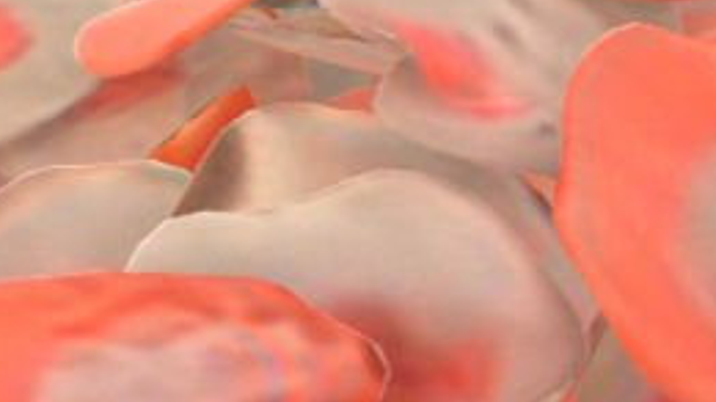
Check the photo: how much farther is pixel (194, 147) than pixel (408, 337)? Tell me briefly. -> Close to 4.8 cm.
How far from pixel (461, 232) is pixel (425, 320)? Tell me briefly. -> Somewhere around 1.5 cm.
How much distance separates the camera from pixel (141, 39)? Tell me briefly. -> 35.2 cm or so.
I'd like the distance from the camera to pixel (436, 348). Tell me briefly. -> Depth: 30.3 cm.
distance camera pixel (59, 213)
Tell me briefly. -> 33.8 cm.
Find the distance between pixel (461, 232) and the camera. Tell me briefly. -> That's 30.9 cm.
